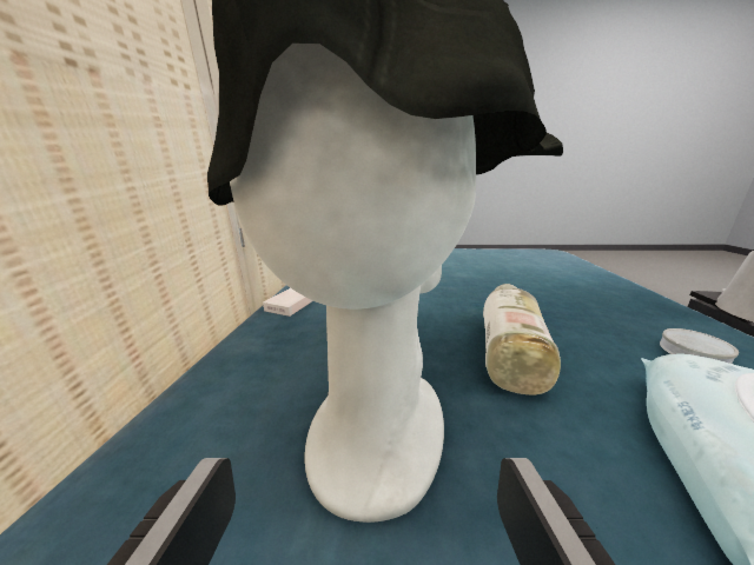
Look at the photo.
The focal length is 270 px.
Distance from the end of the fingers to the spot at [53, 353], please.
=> approximately 430 millimetres
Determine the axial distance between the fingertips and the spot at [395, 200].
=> approximately 20 millimetres
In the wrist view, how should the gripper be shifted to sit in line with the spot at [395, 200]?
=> 10 millimetres to the right; 88 millimetres up
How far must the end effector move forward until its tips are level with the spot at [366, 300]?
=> approximately 44 millimetres
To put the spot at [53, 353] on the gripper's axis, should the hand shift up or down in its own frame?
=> down
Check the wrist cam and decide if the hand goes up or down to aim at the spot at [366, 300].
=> up
